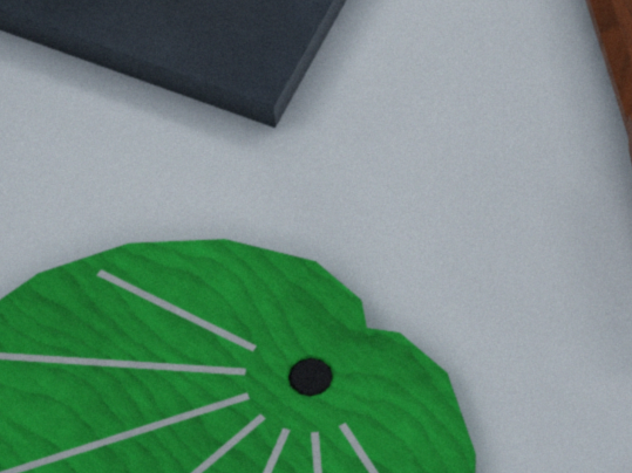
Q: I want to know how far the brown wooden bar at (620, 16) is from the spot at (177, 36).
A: Taking depth into account, the brown wooden bar at (620, 16) and the spot at (177, 36) are 0.4 ft apart.
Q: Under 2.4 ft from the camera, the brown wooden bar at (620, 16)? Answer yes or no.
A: no
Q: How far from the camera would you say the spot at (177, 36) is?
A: The spot at (177, 36) is at a depth of 4.1 ft.
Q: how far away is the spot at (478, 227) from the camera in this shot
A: From where the picture was taken, the spot at (478, 227) is about 4.0 ft away.
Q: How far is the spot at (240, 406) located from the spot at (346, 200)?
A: The 3D distance between the spot at (240, 406) and the spot at (346, 200) comes to 0.2 ft.
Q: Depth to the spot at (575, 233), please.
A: Relative to the camera, the spot at (575, 233) sits at a depth of 4.0 ft.
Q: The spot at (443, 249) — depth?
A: The estimated depth of the spot at (443, 249) from the camera is 4.0 ft.
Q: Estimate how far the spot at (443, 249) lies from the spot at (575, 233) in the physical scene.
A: Going straight from the spot at (575, 233) to the spot at (443, 249) covers 0.1 ft.
